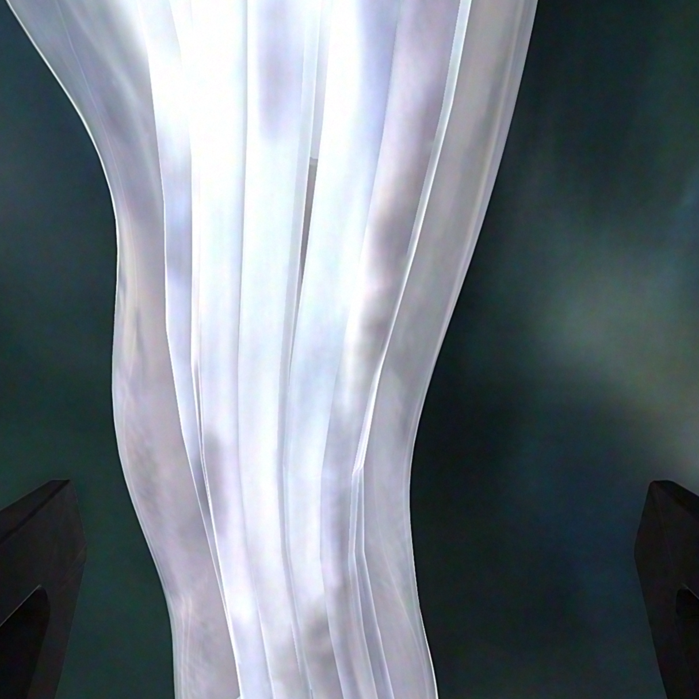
### Looking at this photo, what's the depth of the spot at pixel [77, 286], in centimetres? Reply in plain English.
12.7 centimeters, roughly.

### Does the spot at pixel [32, 154] appear closer to the camera than the spot at pixel [476, 530] in this picture? Yes or no?
yes

### Find the distance between the spot at pixel [637, 420] and the camera. In centimetres, please. Reply in plain English.
The depth is 14.2 centimeters.

